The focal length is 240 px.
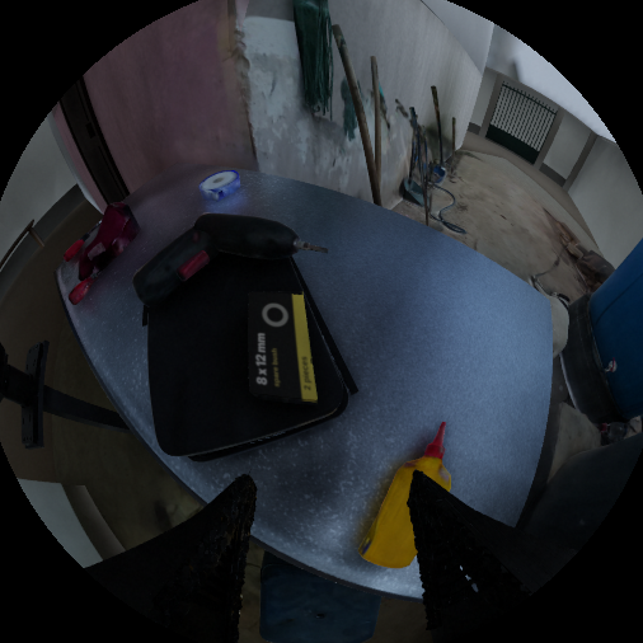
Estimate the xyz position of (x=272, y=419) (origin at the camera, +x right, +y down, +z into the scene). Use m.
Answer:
(-0.037, 0.075, 0.167)

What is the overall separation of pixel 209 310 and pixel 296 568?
572 millimetres

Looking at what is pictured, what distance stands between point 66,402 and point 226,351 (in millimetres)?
474

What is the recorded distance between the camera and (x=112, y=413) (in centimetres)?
40.5

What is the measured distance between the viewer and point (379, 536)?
5.72 inches

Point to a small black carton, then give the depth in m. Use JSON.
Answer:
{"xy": [276, 329], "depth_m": 0.175}

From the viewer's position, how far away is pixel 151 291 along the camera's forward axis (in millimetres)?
193

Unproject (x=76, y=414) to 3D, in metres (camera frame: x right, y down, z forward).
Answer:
(-0.521, 0.199, 0.281)

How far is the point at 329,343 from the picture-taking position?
24.0cm

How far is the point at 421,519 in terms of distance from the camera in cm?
6.3

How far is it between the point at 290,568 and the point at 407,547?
416 mm

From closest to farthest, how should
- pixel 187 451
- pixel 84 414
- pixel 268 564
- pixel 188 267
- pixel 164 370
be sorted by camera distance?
pixel 187 451
pixel 164 370
pixel 188 267
pixel 84 414
pixel 268 564

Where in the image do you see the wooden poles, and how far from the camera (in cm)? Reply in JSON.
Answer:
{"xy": [372, 174], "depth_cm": 56.4}

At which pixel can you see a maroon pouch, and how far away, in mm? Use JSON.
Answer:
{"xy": [117, 231], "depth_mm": 320}

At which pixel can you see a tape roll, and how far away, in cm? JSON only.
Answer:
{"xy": [230, 182], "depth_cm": 41.0}

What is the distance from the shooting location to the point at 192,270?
8.31 inches

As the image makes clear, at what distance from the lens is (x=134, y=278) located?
192mm

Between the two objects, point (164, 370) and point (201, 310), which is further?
point (201, 310)

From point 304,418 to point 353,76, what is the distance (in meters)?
0.734

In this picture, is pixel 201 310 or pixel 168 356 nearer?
pixel 168 356

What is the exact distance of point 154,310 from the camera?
8.36 inches
